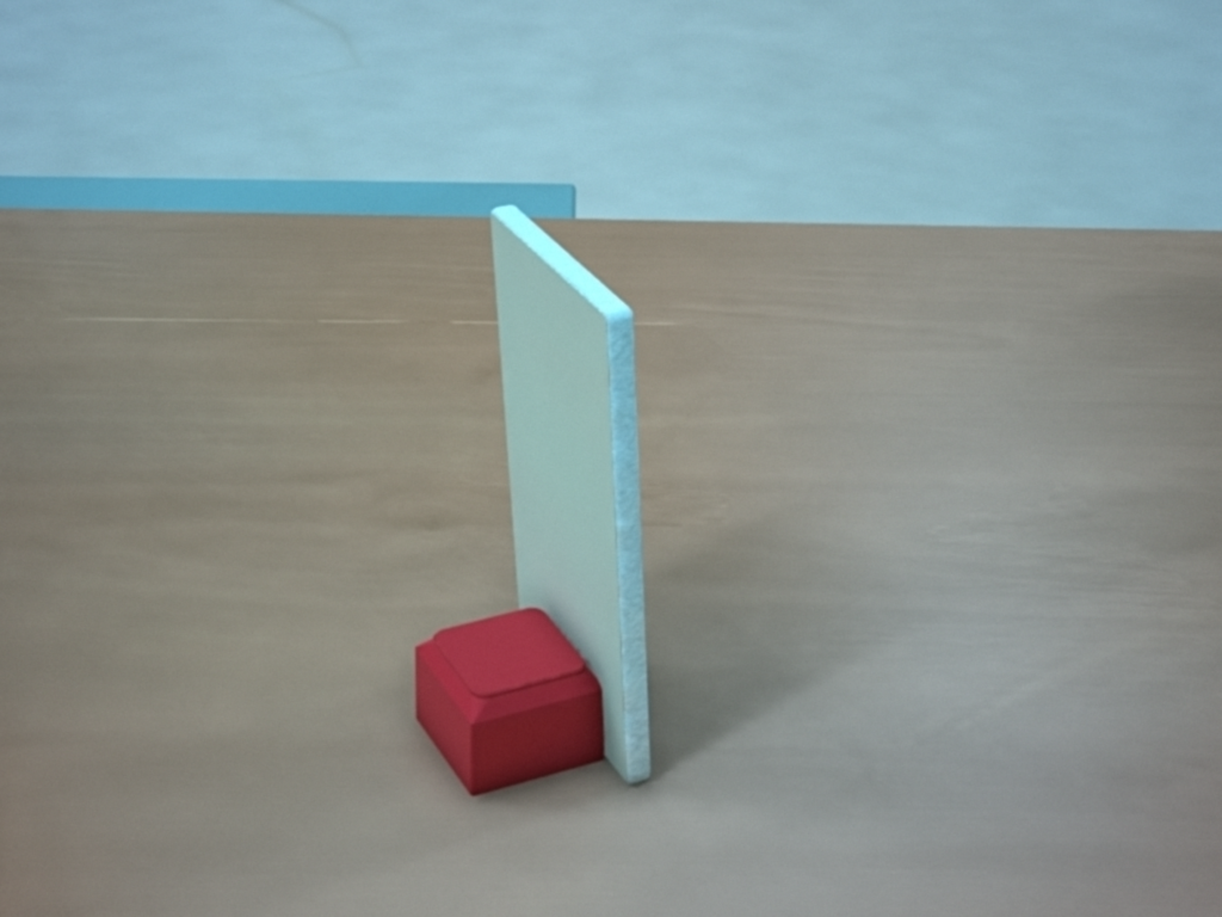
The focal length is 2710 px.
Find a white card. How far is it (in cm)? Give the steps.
Position in the image: (519, 703)
Edges: (512, 205), (534, 779)
Size in pixels = √((534 - 512)² + (779 - 205)²) = 574 px
Actual size ≈ 12.3 cm
Depth = focal length · actual size / size in pixels = 2710 · 12.3 / 574 = 58.1 cm
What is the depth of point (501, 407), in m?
0.722
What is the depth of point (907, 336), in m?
0.761
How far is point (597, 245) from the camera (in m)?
0.807
